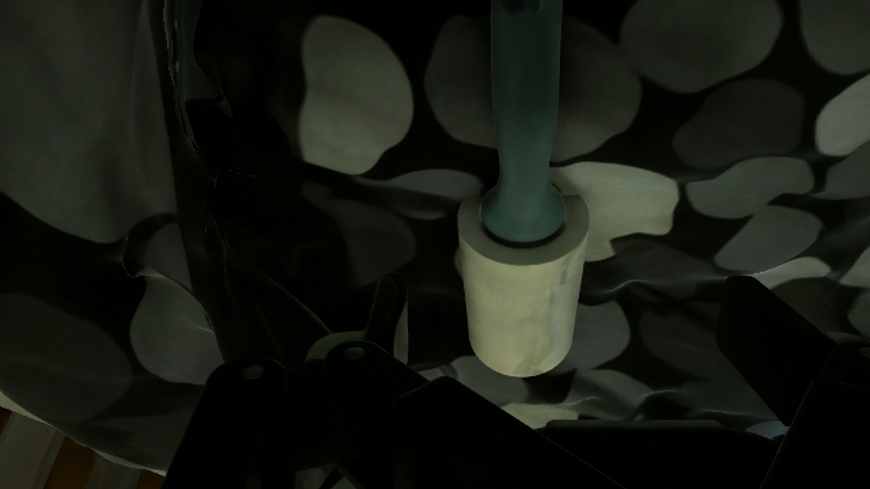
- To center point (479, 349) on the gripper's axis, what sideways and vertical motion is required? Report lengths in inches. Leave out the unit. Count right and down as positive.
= (-0.4, 4.0)
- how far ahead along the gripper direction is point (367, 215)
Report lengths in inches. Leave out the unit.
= 4.8
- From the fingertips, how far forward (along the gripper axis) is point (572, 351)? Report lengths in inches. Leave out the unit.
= 7.1
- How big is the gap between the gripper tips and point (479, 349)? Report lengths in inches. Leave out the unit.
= 6.6
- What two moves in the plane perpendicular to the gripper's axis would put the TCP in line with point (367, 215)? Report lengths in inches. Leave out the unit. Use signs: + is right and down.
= (-2.8, 0.7)
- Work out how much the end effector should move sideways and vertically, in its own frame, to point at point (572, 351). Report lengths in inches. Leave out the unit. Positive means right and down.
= (2.2, 5.1)
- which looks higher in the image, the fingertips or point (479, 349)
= the fingertips
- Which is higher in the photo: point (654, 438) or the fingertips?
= the fingertips
